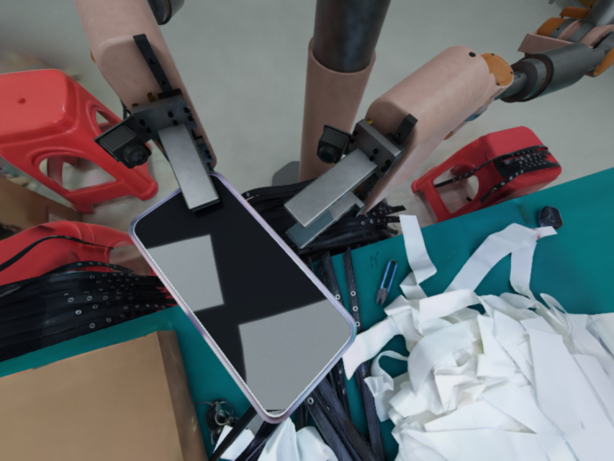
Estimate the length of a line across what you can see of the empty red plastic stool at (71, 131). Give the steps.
True size ≈ 42.7 cm
Opposite edges: (35, 179), (97, 98)
Size in pixels = √((97 - 35)² + (179 - 98)²) = 102 px
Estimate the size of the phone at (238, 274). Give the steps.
True size ≈ 17.3 cm
Opposite edges: (176, 189), (318, 383)
Size in pixels = √((318 - 176)² + (383 - 189)²) = 240 px
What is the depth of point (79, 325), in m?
0.527
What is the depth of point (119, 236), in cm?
87.6
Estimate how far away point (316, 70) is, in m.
0.574
